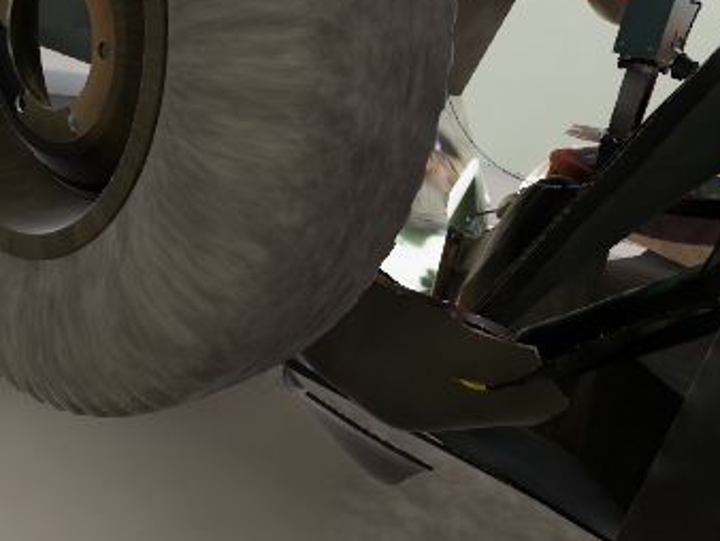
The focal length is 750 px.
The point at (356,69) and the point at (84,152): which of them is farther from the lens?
The point at (84,152)
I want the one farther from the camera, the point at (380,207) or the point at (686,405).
The point at (380,207)
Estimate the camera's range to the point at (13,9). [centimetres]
83.1 cm
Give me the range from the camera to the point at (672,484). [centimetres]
42.3 cm
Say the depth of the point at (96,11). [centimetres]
64.8 cm
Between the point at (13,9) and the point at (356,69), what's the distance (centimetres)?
54.7 cm
